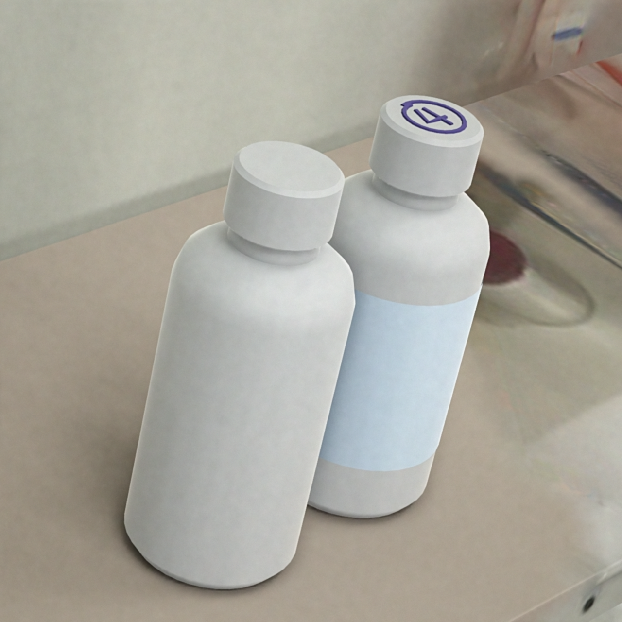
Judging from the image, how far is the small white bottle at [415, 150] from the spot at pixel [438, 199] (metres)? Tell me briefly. About 0.017m.
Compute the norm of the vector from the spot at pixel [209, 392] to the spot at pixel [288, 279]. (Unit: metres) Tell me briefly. Looks like 0.034m.
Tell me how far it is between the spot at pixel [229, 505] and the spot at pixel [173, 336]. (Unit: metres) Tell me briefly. Close to 0.045m.
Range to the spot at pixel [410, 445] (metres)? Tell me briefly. The spot at pixel [410, 445] sits about 0.618m away.
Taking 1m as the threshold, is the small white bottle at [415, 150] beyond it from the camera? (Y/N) N
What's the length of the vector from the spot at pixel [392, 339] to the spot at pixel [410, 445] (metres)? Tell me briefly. About 0.036m, straight-line.
